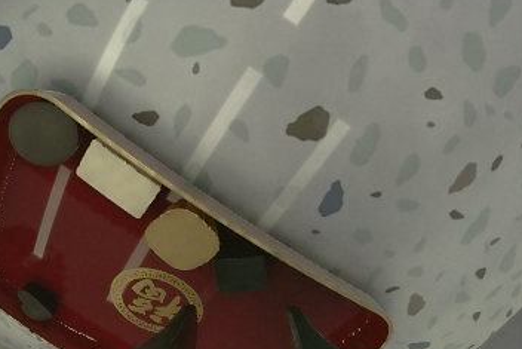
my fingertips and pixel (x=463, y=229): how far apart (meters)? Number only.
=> 0.131
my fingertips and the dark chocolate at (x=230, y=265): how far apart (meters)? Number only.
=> 0.032
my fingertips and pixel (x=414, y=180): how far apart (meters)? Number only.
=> 0.107
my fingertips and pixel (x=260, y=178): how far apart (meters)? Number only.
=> 0.071
